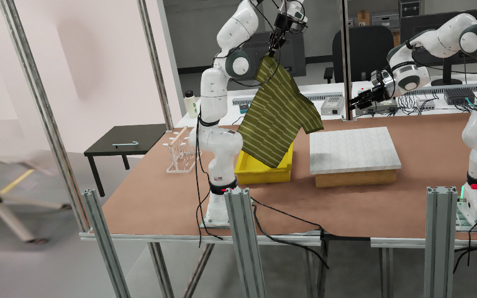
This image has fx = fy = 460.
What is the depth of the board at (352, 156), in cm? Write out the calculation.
Physical span ≈ 40.0 cm
Edge pixels: (309, 159), (397, 154)
Apparent span = √((397 - 309)² + (159 - 154)²) = 88 px
Distance = focal length · physical span / apparent span = 460 · 40.0 / 88 = 209.1 cm
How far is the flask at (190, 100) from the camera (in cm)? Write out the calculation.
Physical span ≈ 20.3 cm
Edge pixels: (188, 90), (194, 117)
Apparent span = √((194 - 188)² + (117 - 90)²) = 28 px
Distance = focal length · physical span / apparent span = 460 · 20.3 / 28 = 333.5 cm
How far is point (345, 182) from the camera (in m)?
2.103
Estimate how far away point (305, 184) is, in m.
2.187
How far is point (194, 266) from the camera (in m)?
2.931
